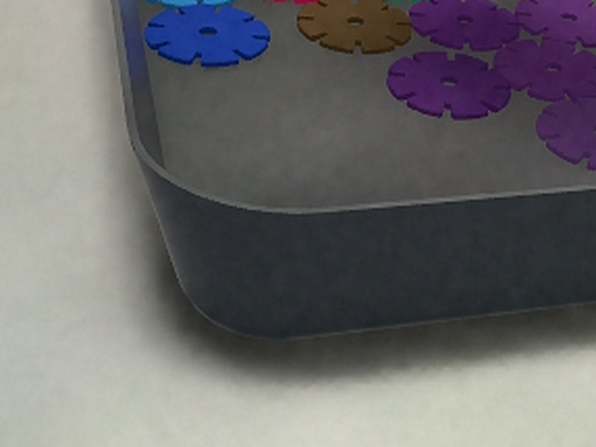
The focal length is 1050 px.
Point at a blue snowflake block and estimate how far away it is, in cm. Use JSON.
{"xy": [173, 25], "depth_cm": 27.8}
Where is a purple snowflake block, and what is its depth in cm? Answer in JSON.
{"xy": [592, 75], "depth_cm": 28.4}
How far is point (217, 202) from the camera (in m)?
0.17
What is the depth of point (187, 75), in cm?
26.3
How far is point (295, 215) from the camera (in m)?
0.17
